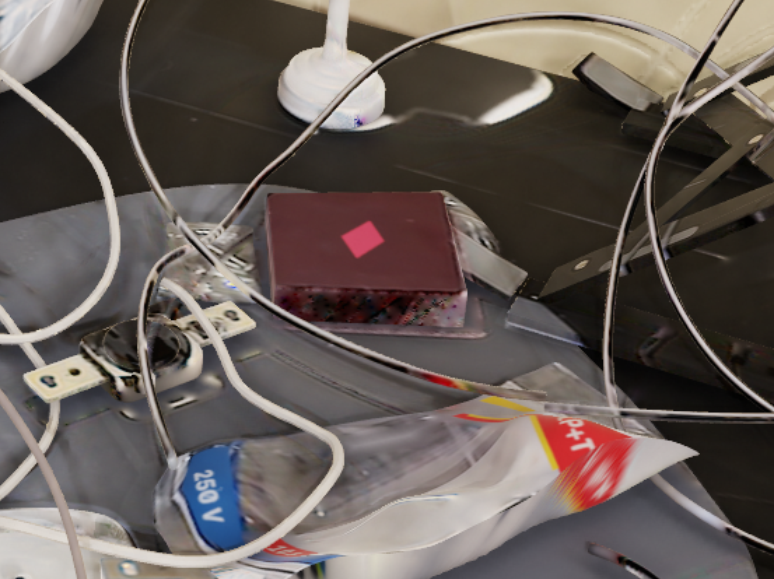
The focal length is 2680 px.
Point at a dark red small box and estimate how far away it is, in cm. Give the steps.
Pixel: (395, 267)
Opposite edges: (267, 259), (459, 259)
Size in pixels = 459 - 267 = 192 px
Actual size ≈ 7.6 cm
Distance from the camera = focal length · actual size / size in pixels = 2680 · 7.6 / 192 = 106.1 cm
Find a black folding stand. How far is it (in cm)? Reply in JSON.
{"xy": [742, 141], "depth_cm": 109.1}
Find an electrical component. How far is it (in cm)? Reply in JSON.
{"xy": [112, 358], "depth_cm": 101.2}
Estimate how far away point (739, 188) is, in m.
1.146
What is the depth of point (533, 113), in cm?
119.6
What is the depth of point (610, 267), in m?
1.028
